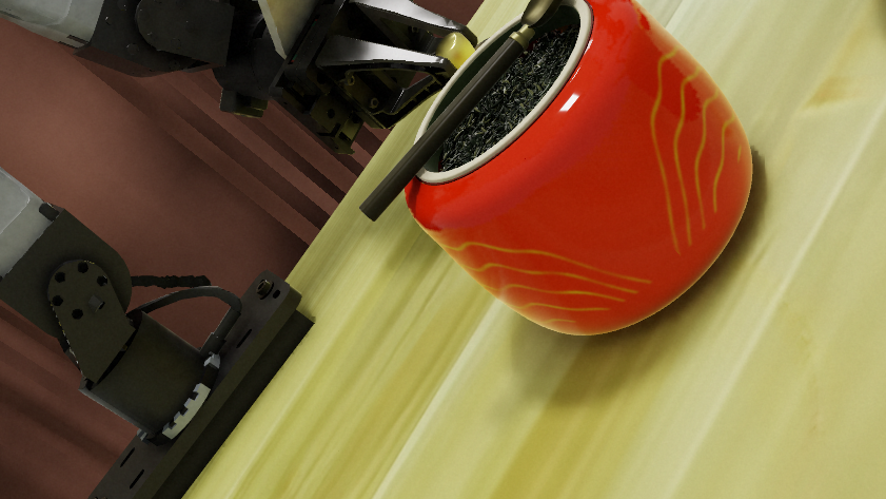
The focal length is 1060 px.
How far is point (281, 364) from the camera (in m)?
0.678
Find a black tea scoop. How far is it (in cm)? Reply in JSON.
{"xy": [375, 199], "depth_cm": 42.8}
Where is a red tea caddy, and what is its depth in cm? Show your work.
Position in the image: (594, 151)
Opposite edges: (499, 299), (694, 58)
Size in the image = sqrt((694 - 499)^2 + (299 - 58)^2) = 310 px
True size ≈ 12.0 cm
Distance from the camera = focal length * true size / size in the image = 1060 * 12.0 / 310 = 41.0 cm
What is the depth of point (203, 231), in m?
1.745
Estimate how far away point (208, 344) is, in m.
0.681
